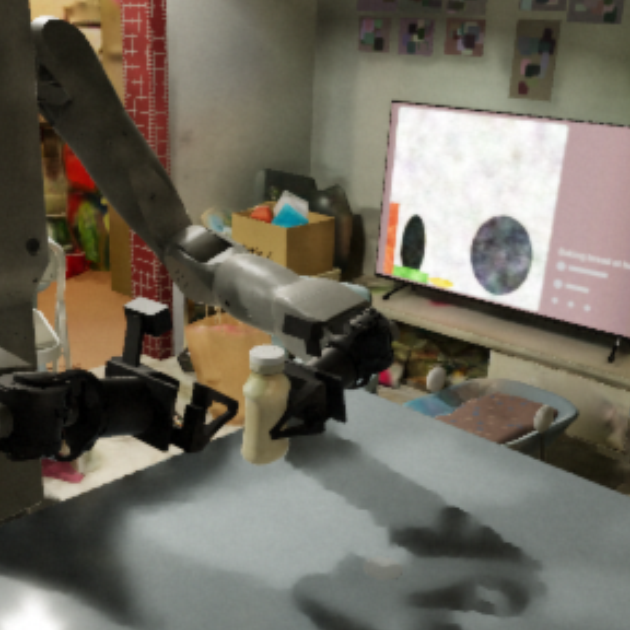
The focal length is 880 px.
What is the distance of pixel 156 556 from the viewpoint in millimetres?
1011

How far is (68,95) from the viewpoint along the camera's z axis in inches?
57.42

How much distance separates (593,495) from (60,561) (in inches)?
28.11

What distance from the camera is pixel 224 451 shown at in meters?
1.266

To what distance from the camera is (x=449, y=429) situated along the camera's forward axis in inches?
54.33

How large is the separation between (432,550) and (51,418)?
519 millimetres

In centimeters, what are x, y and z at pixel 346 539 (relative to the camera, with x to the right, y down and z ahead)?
(3.9, 27.7, 107.0)

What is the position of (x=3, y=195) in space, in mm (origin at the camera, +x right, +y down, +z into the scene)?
(-471, -178, 1340)

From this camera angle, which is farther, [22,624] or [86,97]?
[86,97]

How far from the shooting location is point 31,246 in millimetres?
1446

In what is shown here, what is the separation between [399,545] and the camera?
1064mm

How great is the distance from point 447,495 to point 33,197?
776 millimetres

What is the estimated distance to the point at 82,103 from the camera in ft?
4.790

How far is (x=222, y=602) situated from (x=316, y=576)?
4.62 inches

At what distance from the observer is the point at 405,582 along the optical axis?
99.3cm
